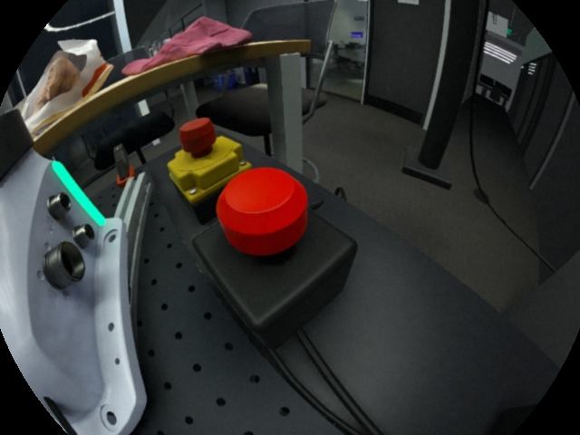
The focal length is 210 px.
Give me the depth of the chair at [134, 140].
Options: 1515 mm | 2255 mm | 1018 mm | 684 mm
684 mm

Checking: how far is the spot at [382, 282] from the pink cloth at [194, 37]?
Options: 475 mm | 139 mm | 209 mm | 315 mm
475 mm

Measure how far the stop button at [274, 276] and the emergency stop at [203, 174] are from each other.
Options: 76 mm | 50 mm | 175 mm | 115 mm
115 mm

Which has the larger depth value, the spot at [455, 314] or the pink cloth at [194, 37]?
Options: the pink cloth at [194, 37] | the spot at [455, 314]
the pink cloth at [194, 37]

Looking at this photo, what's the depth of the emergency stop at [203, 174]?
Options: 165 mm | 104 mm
165 mm

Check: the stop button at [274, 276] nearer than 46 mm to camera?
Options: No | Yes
No

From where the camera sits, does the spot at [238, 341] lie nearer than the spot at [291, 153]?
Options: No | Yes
Yes

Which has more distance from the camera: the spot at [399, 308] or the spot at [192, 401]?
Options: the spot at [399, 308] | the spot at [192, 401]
the spot at [399, 308]

